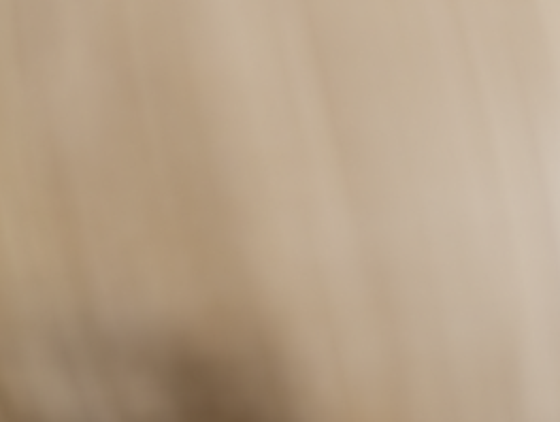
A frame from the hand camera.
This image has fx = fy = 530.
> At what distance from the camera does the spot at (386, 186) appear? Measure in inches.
3.8 in or so.
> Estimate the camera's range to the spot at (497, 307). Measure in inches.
Roughly 3.6 in from the viewpoint.
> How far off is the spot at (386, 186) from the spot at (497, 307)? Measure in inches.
Just about 1.2 in.
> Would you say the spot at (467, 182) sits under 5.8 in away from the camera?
Yes.
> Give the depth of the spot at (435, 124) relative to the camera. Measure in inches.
Maybe 3.7 in.
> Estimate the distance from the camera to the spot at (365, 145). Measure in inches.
Approximately 3.8 in.
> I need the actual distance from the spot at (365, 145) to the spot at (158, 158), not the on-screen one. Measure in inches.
roughly 1.5 in
